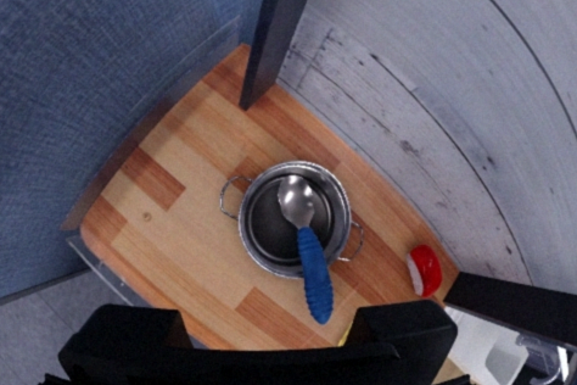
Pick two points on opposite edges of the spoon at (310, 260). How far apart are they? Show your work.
Actual size: about 13.5 cm
Edge pixels: (290, 175), (326, 322)
Size in pixels = sqrt((326 - 290)^2 + (322 - 175)^2) = 151 px
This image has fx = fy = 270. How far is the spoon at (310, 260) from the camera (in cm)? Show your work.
Distance from the camera = focal length * actual size / size in pixels = 270 * 13.5 / 151 = 24.1 cm
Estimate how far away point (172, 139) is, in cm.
24.3
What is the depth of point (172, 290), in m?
0.243
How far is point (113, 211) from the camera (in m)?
0.237
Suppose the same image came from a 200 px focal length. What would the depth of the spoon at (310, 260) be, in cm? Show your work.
Distance from the camera = focal length * actual size / size in pixels = 200 * 13.5 / 151 = 17.9 cm
